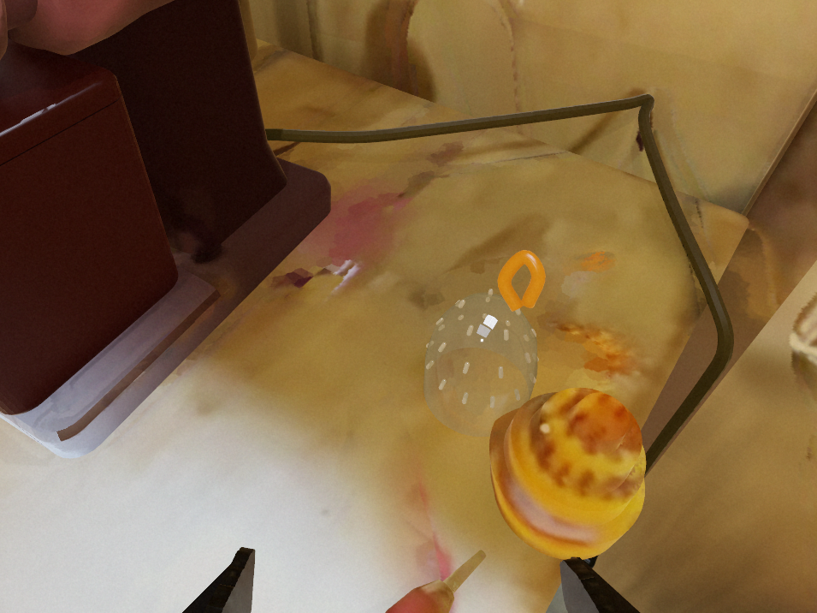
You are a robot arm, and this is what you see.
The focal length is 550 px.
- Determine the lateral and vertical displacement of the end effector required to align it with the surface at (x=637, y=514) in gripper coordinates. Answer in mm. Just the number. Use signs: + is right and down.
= (83, 38)
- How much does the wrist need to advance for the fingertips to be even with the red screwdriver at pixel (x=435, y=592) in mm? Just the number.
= 57
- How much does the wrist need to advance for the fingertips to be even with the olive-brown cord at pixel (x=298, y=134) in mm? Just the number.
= 233
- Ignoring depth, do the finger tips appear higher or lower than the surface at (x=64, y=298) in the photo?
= lower
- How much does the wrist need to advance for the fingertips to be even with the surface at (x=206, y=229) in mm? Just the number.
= 182
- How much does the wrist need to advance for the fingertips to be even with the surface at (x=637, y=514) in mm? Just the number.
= 73
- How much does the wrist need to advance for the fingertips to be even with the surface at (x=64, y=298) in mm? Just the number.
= 103
